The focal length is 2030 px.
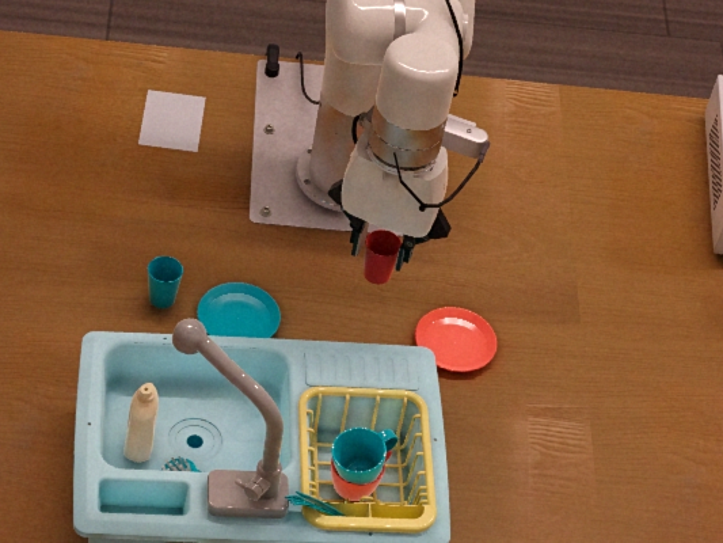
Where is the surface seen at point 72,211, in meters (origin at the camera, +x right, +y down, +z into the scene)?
(-0.356, -0.074, 2.502)

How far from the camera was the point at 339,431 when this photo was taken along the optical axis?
7.474ft

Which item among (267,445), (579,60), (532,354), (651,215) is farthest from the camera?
(579,60)

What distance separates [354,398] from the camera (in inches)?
88.30

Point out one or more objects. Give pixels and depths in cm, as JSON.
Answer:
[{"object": "teal teacup", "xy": [364, 464], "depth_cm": 220.8}, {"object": "yellow dish rack", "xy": [398, 515], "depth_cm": 215.2}, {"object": "red cup", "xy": [376, 254], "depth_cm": 228.2}, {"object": "cream detergent bottle", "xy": [144, 413], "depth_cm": 216.2}, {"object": "teal cup", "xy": [158, 284], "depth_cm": 237.9}]

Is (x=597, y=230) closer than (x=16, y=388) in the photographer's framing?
No

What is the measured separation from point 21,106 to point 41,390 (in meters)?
0.463

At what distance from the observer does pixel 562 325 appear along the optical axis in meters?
2.484

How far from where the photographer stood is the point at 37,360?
7.680ft

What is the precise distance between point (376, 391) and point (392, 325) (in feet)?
0.729

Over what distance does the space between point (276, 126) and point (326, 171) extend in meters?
0.145

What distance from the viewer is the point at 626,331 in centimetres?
249.0

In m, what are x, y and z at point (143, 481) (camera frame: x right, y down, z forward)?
(-0.229, 0.220, 2.127)

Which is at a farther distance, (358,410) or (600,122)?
(600,122)

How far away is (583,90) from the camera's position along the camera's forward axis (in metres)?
2.773

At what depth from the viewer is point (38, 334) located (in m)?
2.366

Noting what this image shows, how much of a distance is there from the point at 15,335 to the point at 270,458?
44.3cm

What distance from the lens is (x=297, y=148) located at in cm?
262.3
